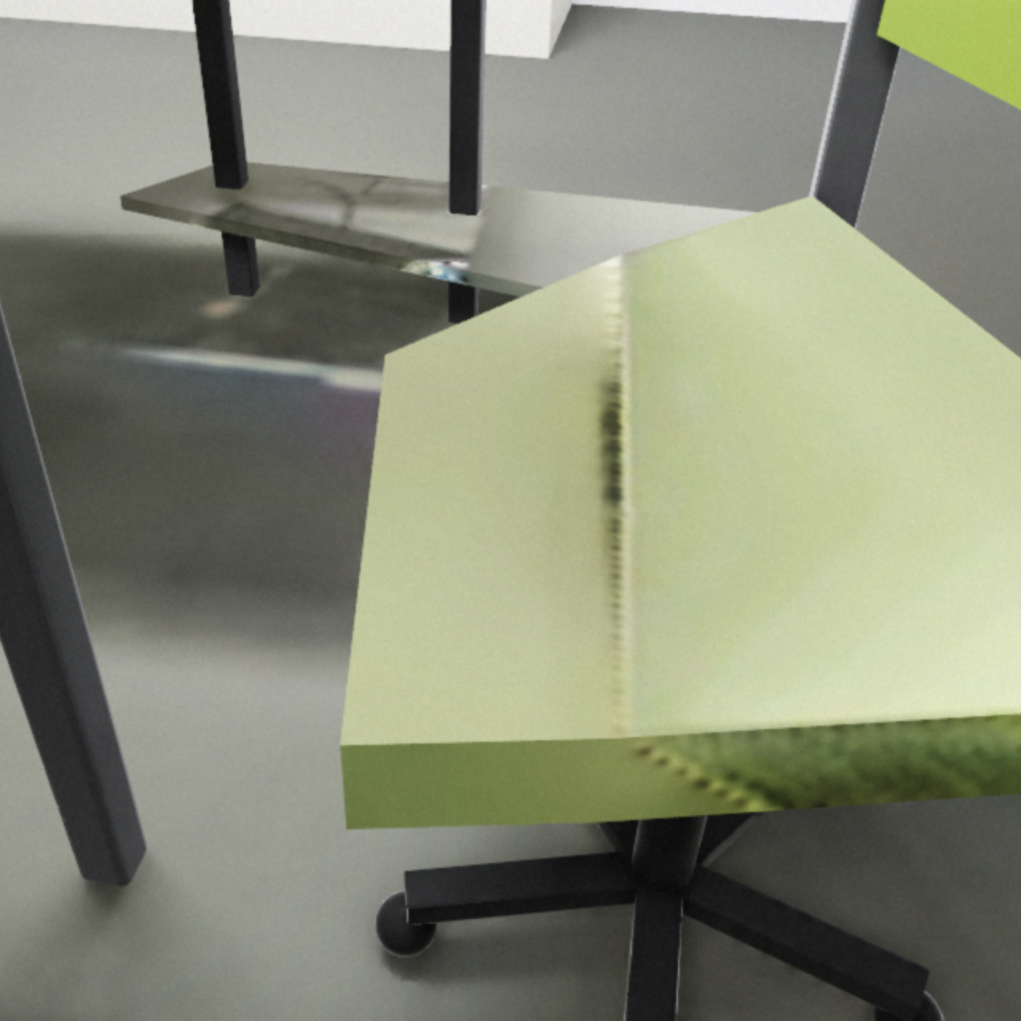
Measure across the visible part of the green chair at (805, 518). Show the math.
Actual size ~ 58.5 cm
Edges: (805, 197), (805, 972)
Size in the image = 972 - 197 = 775 px
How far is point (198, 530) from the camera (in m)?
1.31
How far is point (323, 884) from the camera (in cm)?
95.6
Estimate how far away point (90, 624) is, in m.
1.19
